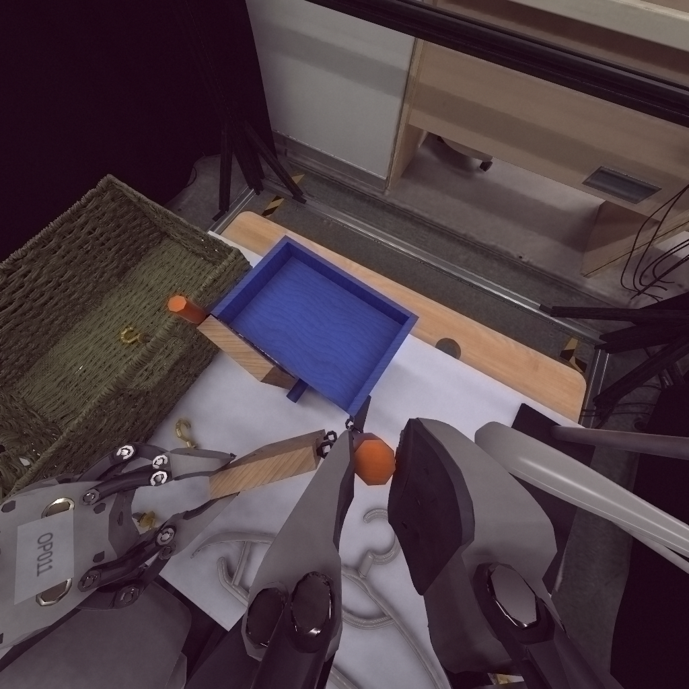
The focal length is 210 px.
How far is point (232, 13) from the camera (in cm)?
77.3
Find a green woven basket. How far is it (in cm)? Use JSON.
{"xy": [77, 446], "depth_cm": 24.6}
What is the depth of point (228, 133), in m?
1.003
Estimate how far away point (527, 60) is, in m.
0.508
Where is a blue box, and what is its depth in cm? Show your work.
Position in the image: (293, 322)
Edge pixels: (236, 285), (381, 374)
Size in pixels = √((381 - 236)² + (374 - 285)²) = 170 px
Actual size ≈ 16.9 cm
Distance = focal length · actual size / size in pixels = 210 · 16.9 / 170 = 20.9 cm
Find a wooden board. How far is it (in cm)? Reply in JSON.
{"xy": [225, 342], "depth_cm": 20.0}
